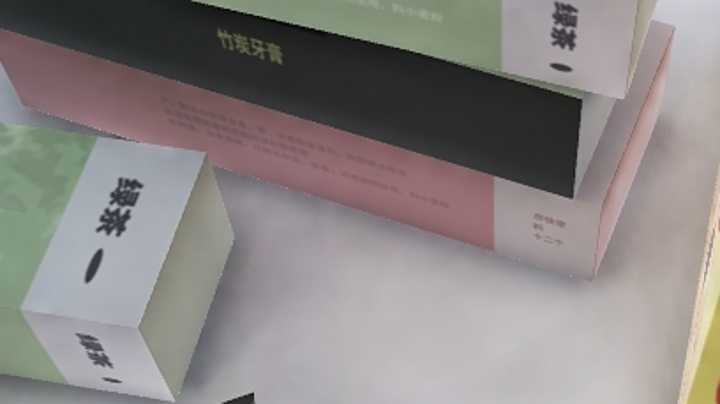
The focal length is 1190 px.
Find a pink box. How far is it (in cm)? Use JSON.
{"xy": [576, 233], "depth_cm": 31.7}
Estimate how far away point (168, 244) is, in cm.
29.2
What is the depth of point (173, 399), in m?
0.312
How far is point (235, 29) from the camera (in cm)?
29.4
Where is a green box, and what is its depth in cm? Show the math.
Position in the image: (96, 240)
Opposite edges: (57, 382), (93, 136)
Size in the image = sqrt((93 - 57)^2 + (382 - 136)^2) = 249 px
True size ≈ 6.5 cm
Distance = focal length * true size / size in the image = 1190 * 6.5 / 249 = 31.1 cm
